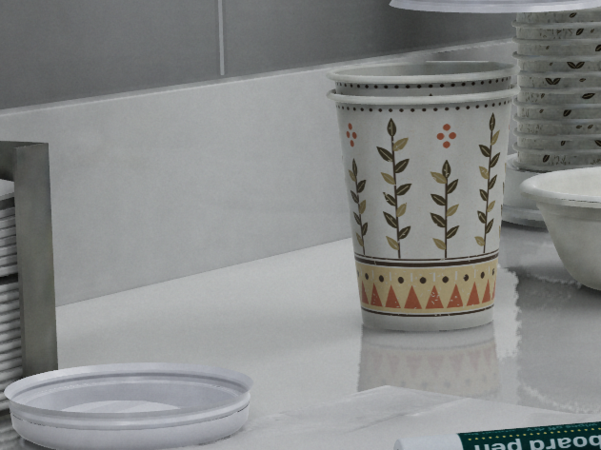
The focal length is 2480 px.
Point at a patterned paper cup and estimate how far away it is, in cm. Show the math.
Position in the image: (441, 157)
Endpoints: (346, 195), (503, 195)
Size in the image = 503 - 346 = 157 px
True size ≈ 7.3 cm
Distance from the camera = focal length * true size / size in the image = 2480 * 7.3 / 157 = 115.3 cm
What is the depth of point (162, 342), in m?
1.159
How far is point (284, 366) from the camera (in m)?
1.090
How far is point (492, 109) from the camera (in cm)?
114.2
